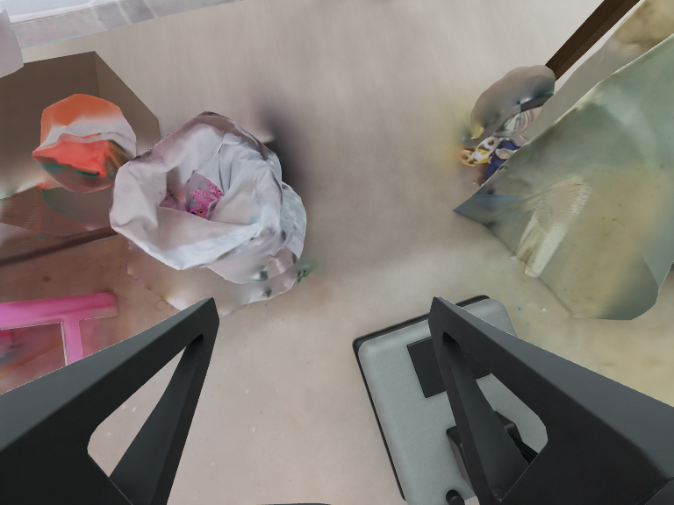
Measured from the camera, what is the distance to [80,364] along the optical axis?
63 millimetres

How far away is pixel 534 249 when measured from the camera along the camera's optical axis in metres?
0.945

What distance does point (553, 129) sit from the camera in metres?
0.715

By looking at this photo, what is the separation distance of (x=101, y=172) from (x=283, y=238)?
1.411 feet

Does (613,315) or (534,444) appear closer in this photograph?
(534,444)

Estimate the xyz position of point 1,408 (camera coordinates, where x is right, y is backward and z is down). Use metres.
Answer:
(-0.059, -0.049, 0.027)

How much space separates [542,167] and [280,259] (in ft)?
2.520

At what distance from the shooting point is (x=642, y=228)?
646 mm

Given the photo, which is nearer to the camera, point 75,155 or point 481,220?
point 75,155

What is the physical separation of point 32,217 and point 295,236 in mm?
791

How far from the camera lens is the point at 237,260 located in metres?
0.735

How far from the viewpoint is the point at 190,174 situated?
749 millimetres

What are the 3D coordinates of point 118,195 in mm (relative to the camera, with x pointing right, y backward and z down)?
(-485, -617, -125)

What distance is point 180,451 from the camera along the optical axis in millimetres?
89

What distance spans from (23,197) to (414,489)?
128.9cm

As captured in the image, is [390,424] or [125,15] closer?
[125,15]

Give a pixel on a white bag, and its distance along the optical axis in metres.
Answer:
[234,226], 0.697 metres

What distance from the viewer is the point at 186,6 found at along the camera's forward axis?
0.368 meters

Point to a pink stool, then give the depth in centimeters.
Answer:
[38, 312], 73.2 centimeters
